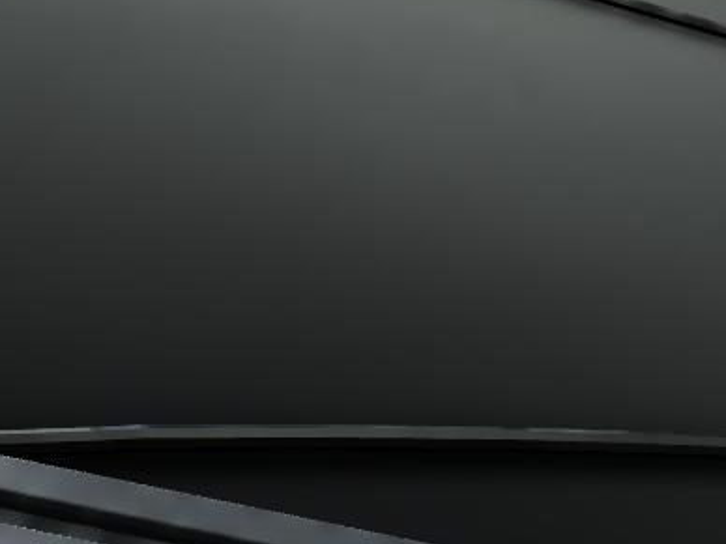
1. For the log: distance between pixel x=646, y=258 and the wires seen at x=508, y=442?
13.1 cm
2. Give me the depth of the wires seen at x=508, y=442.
36.3 cm
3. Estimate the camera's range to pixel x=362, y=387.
38.1 cm
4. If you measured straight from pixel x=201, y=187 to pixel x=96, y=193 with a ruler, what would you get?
3.5 cm
